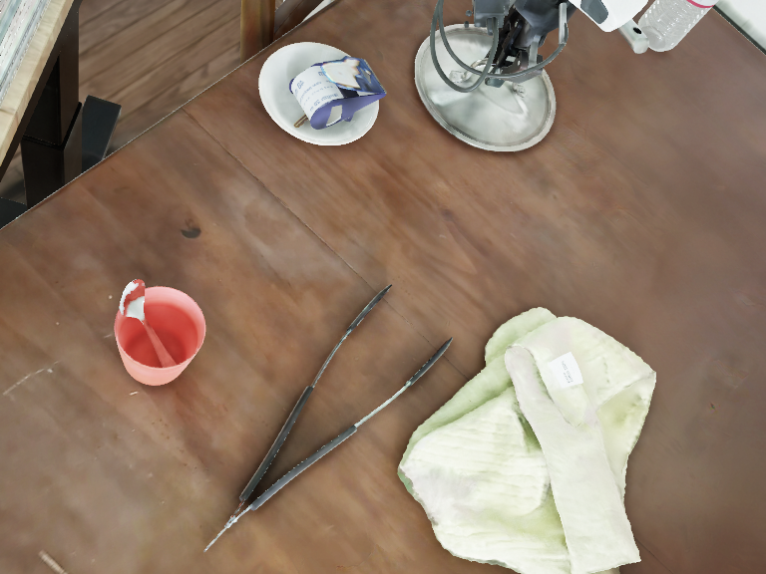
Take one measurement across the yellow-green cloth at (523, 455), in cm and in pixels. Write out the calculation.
Actual size ≈ 28.1 cm
Edge pixels: (514, 570), (536, 308)
Size in pixels = √((536 - 514)² + (570 - 308)²) = 263 px
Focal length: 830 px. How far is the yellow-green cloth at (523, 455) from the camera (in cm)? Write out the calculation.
Distance = focal length × actual size / size in pixels = 830 × 28.1 / 263 = 88.7 cm
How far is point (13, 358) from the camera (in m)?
0.749
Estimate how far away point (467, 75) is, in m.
1.020
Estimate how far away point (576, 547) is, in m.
0.783
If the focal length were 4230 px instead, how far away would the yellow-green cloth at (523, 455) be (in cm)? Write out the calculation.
Distance = focal length × actual size / size in pixels = 4230 × 28.1 / 263 = 452.0 cm
